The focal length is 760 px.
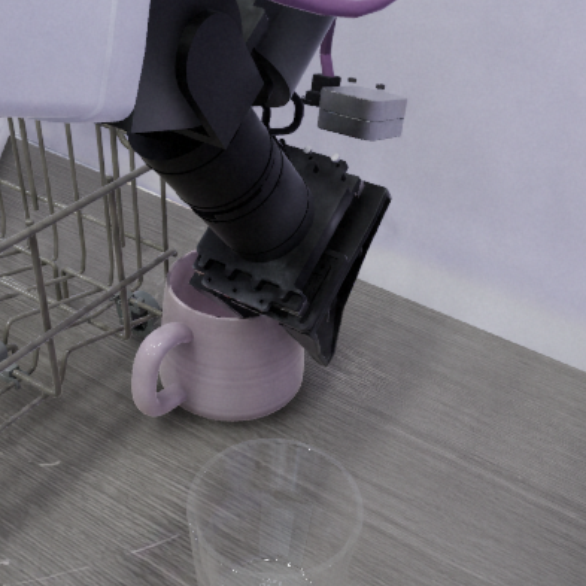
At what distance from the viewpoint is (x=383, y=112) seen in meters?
0.447

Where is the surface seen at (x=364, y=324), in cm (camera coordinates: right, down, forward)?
(5.9, 2.6, 62.3)

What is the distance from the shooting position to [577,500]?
1.599 ft

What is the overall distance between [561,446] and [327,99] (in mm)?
286

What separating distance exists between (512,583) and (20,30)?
38.1 centimetres

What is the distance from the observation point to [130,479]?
47.5 cm

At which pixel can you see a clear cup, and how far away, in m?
(297, 546), 0.416 m

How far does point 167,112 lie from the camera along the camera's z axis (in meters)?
0.292

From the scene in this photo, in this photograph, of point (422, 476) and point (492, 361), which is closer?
point (422, 476)

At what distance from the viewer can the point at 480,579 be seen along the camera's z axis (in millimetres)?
434

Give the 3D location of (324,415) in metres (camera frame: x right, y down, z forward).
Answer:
(0.022, 0.086, 0.534)

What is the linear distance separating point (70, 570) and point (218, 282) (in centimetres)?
18.1

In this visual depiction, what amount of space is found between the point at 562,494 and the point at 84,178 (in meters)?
0.553

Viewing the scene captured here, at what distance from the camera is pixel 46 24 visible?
0.767 ft

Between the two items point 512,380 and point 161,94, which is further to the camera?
point 512,380

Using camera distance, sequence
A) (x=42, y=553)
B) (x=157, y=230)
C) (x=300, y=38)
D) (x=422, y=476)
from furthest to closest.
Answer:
(x=157, y=230)
(x=422, y=476)
(x=42, y=553)
(x=300, y=38)

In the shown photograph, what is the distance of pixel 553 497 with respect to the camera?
0.488 m

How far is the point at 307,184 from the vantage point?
0.444 m
